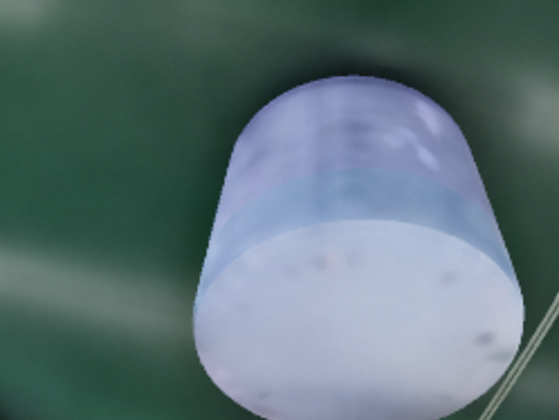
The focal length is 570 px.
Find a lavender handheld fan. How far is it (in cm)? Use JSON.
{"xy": [409, 320], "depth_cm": 10.1}
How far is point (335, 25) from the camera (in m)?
0.126
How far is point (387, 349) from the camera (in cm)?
10.6
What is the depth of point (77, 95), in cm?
13.4
